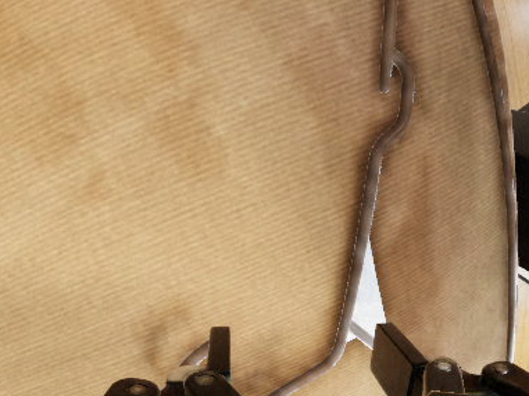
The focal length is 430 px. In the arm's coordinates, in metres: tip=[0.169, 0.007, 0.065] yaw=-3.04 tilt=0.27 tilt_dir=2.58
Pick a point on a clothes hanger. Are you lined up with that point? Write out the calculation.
Clothes hanger: pixel (367, 311)
Going straight down, the gripper lands at: (261, 283)
Error right in the image ≈ 0.060 m
Error up in the image ≈ -0.021 m
Image right, in the arm's axes = (cos(yaw), sin(yaw)) = (cos(-3.04), sin(-3.04)) = (-0.995, -0.101)
Image up, in the arm's axes = (-sin(yaw), cos(yaw)) = (0.101, -0.995)
Move = error right × image right + error up × image up = 0.060 × (-0.995, -0.101) + (-0.021) × (0.101, -0.995) = (-0.062, 0.015) m
Target = tip + move = (0.169, 0.007) + (-0.062, 0.015) = (0.107, 0.022) m
Distance to move = √((-0.062)² + 0.015²) = 0.064 m
Lined up (within 0.02 m)? 0.064 ≥ 0.02, so no
